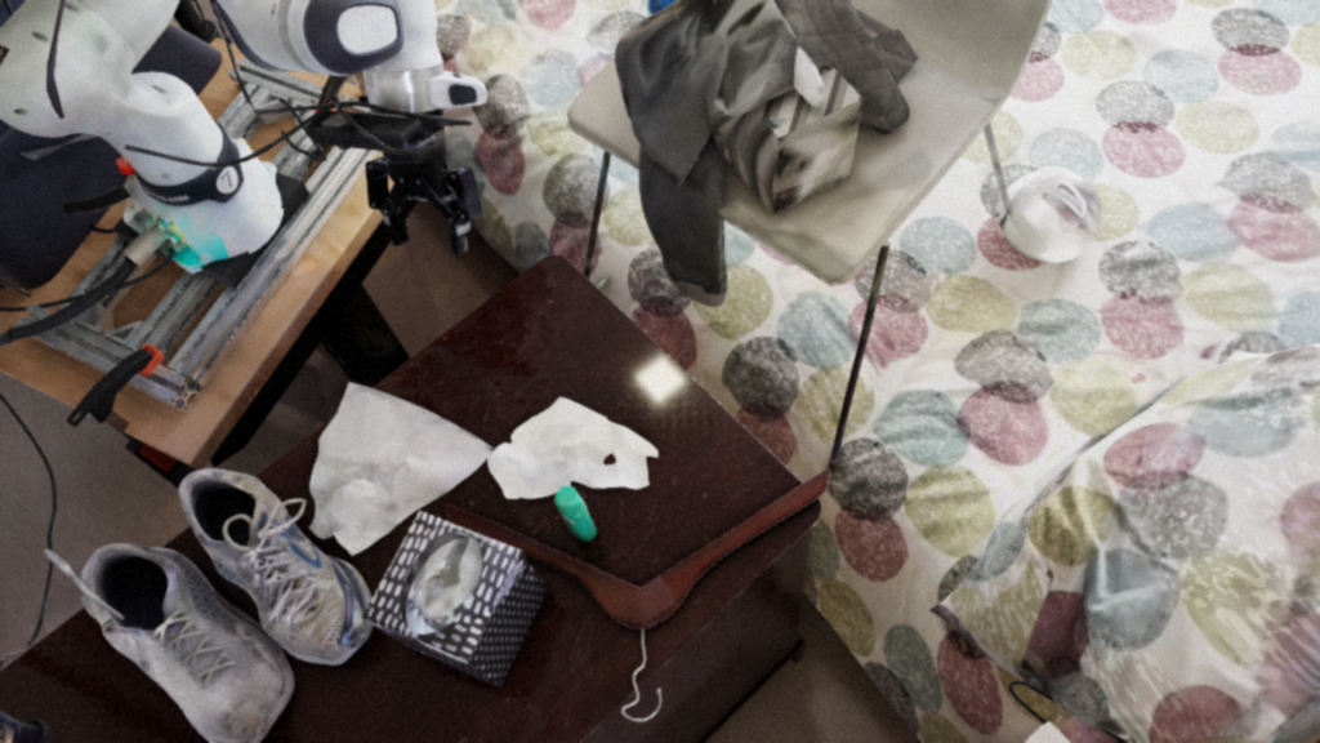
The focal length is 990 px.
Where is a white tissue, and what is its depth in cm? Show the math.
Location: (392, 467)
Edges: (349, 552), (424, 409)
Size in pixels = √((424 - 349)² + (552 - 409)²) = 161 px
Actual size ≈ 18.6 cm
Depth = focal length · actual size / size in pixels = 990 · 18.6 / 161 = 114.4 cm
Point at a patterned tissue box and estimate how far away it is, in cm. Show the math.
Location: (426, 587)
Edges: (429, 656), (486, 536)
Size in pixels = √((486 - 429)² + (656 - 536)²) = 133 px
Actual size ≈ 13.8 cm
Depth = focal length · actual size / size in pixels = 990 · 13.8 / 133 = 102.7 cm
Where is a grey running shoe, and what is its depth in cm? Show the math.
Location: (330, 588)
Edges: (212, 468), (350, 656)
Size in pixels = √((350 - 212)² + (656 - 468)²) = 233 px
Actual size ≈ 24.9 cm
Depth = focal length · actual size / size in pixels = 990 · 24.9 / 233 = 105.8 cm
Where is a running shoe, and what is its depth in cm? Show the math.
Location: (231, 655)
Edges: (99, 548), (274, 723)
Size in pixels = √((274 - 99)² + (723 - 548)²) = 247 px
Actual size ≈ 25.7 cm
Depth = focal length · actual size / size in pixels = 990 · 25.7 / 247 = 103.0 cm
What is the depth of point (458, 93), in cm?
111.1
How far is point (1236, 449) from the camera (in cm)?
121.3
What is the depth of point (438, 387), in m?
1.191
